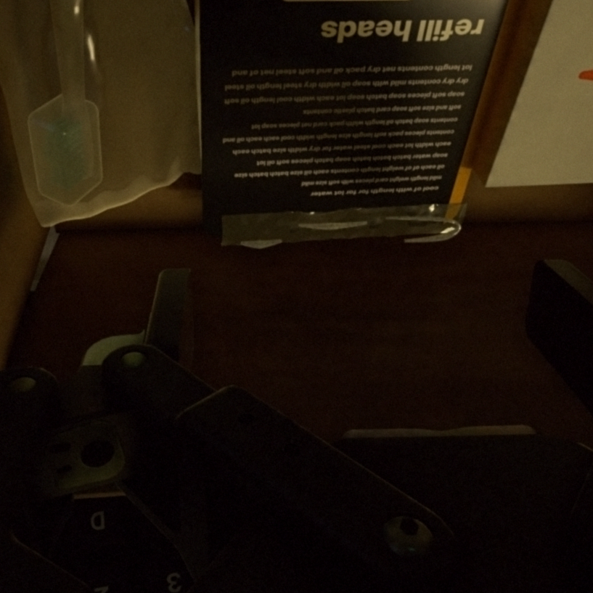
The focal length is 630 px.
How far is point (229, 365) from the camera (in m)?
0.179
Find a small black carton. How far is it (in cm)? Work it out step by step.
Position in the image: (377, 118)
Edge pixels: (196, 55), (505, 55)
Apparent size = 505 - 196 = 309 px
Physical size ≈ 8.3 cm
Depth = focal length · physical size / apparent size = 630 · 8.3 / 309 = 16.9 cm
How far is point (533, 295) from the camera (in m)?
0.158
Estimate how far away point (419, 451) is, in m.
0.094
